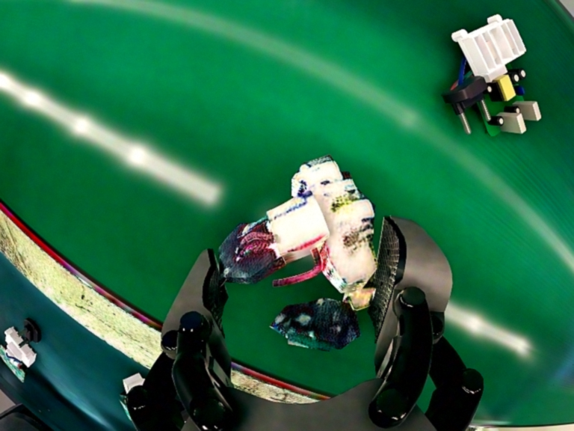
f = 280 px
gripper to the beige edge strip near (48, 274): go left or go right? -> left
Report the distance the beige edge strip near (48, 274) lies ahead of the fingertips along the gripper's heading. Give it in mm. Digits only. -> 11
